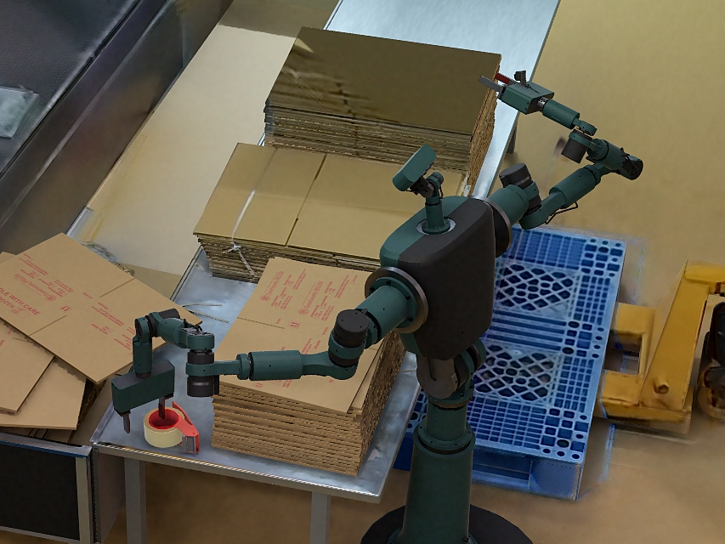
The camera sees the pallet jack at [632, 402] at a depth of 570 cm.
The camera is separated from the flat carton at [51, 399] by 455 cm.
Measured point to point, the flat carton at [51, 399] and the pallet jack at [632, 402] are 197 cm apart.
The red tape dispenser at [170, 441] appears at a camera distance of 447 cm.
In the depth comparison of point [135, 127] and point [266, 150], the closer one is point [266, 150].
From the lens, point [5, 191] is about 526 cm away.
